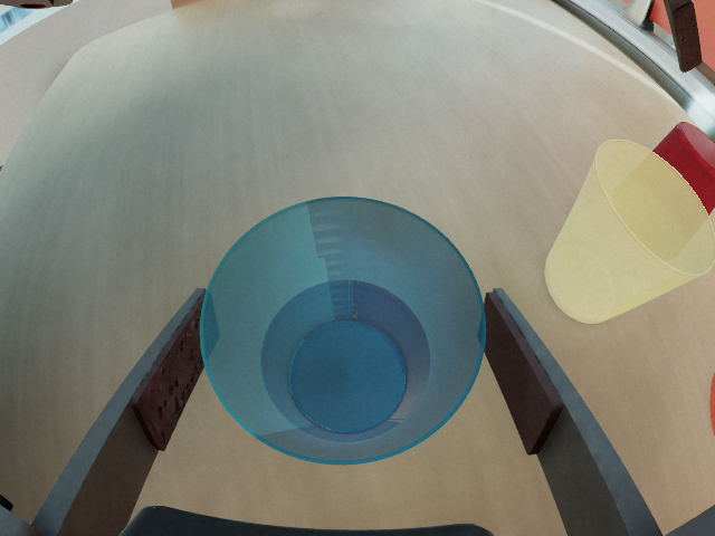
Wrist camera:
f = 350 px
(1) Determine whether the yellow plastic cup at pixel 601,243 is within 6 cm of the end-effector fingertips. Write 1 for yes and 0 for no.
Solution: 0
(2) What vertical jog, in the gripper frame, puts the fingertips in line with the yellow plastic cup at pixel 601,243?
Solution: 2.2 cm up
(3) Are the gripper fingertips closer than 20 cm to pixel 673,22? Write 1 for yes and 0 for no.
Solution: 0
